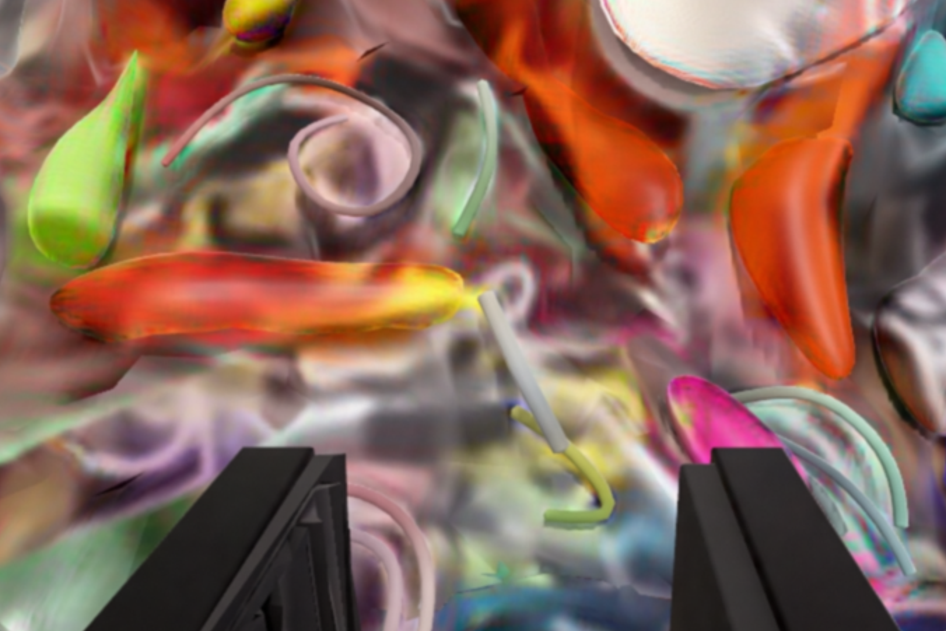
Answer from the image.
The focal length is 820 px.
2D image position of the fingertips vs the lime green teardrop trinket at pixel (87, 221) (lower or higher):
Lower
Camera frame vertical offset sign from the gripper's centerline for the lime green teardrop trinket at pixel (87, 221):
Up
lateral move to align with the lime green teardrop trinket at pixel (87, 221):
2.7 inches left
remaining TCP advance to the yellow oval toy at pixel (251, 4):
3.9 inches
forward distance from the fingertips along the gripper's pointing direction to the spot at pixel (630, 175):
3.3 inches
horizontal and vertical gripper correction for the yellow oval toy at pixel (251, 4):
2.0 inches left and 2.2 inches up
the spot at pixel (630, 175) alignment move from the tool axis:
0.7 inches right and 1.1 inches up
